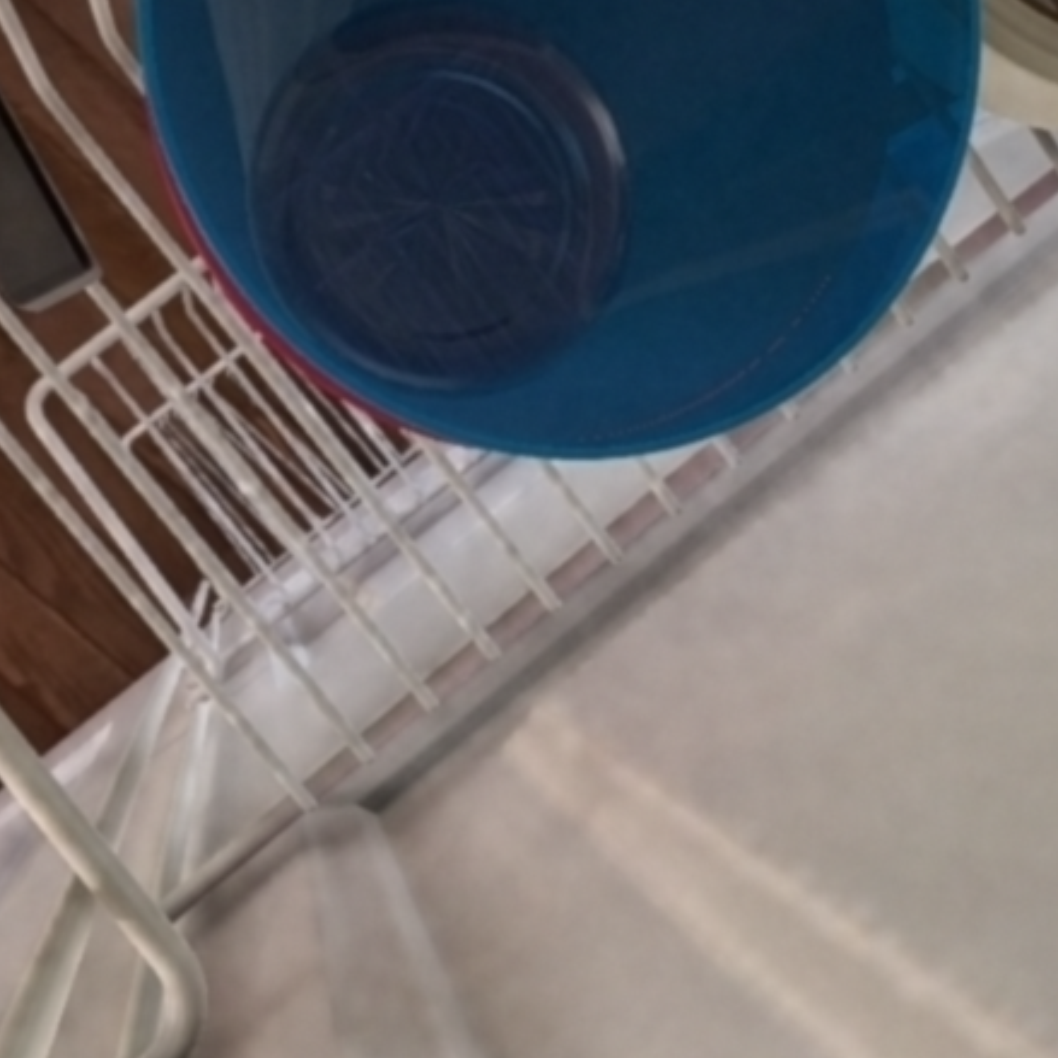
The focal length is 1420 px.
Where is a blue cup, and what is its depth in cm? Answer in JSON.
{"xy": [444, 119], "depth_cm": 20.7}
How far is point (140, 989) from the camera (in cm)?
19.8
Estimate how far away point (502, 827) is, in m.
0.204
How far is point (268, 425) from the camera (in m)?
0.983
